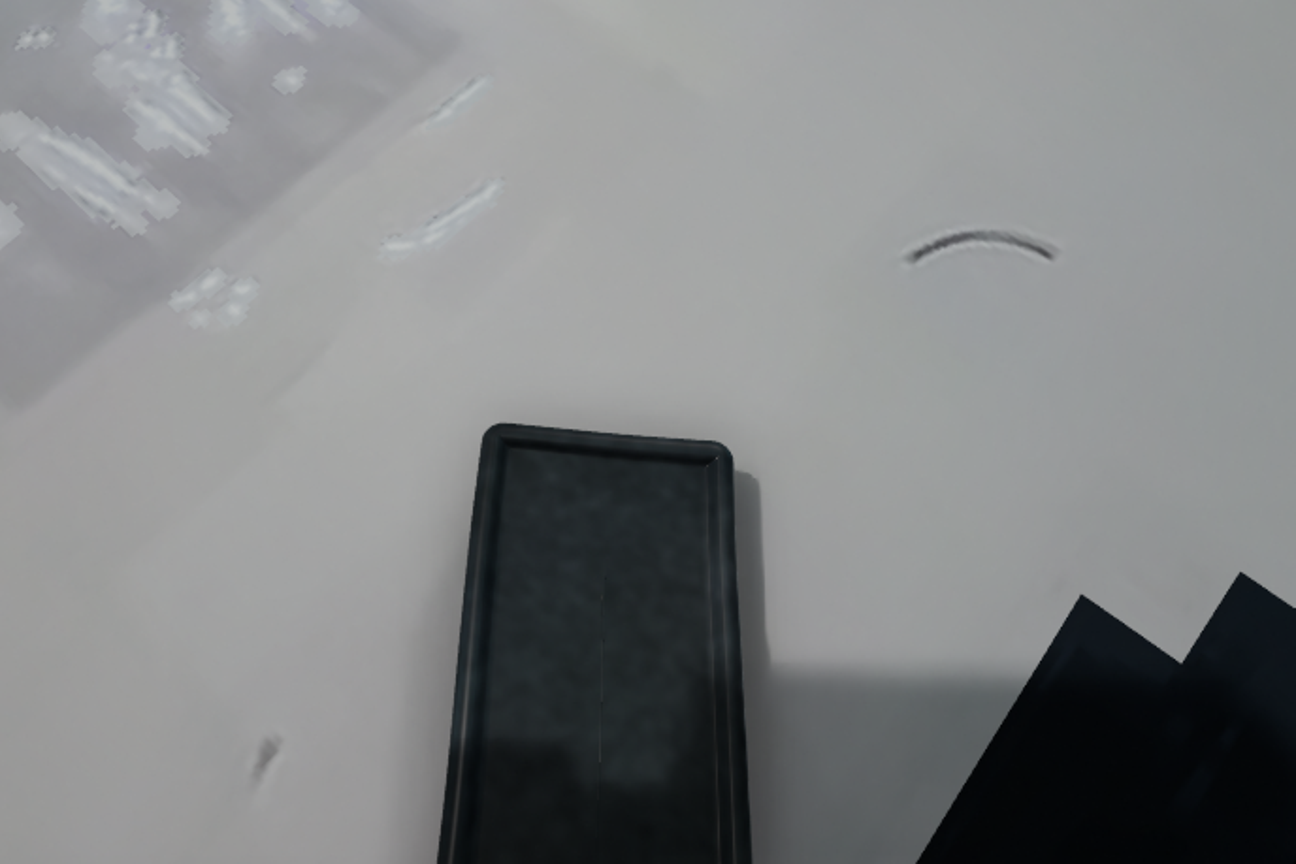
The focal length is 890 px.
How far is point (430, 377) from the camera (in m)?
0.206
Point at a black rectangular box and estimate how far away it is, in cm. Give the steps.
Pixel: (599, 755)
Opposite edges: (459, 643), (741, 643)
Apparent size = 741 - 459 = 282 px
Actual size ~ 4.9 cm
Distance = focal length * actual size / apparent size = 890 * 4.9 / 282 = 15.5 cm
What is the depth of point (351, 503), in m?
0.194
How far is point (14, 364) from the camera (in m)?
0.208
